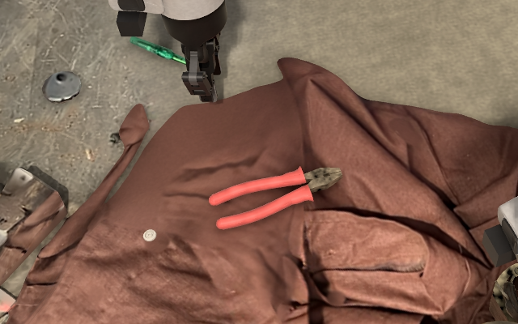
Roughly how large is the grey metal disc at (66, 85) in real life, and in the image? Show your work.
Actual span ≈ 5.7 cm
Edges: (43, 93), (80, 81)
Span in pixels = √((80 - 43)² + (93 - 81)²) = 39 px
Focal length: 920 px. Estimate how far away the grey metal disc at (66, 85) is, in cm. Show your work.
Distance from the camera = focal length · actual span / span in pixels = 920 · 5.7 / 39 = 134.5 cm
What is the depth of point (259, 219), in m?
1.103
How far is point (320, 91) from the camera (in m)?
1.237
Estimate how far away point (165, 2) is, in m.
0.995
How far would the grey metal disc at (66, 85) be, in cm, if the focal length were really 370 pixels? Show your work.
Distance from the camera = focal length · actual span / span in pixels = 370 · 5.7 / 39 = 54.1 cm
